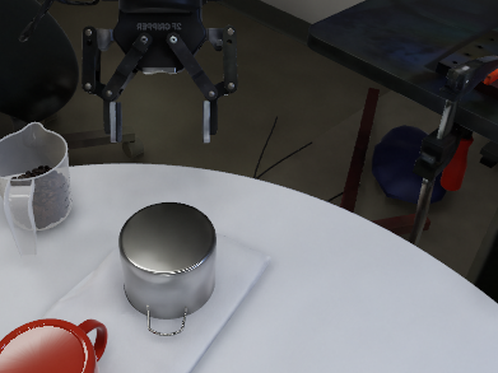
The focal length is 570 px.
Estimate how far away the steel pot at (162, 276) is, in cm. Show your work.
Physical size ≈ 8.6 cm
Opposite edges: (122, 269), (216, 269)
Size in pixels = 216 − 122 = 94 px
Depth = focal length × physical size / size in pixels = 570 × 8.6 / 94 = 52.1 cm
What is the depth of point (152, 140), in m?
1.911
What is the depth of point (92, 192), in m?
0.669
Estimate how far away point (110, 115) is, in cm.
51.2
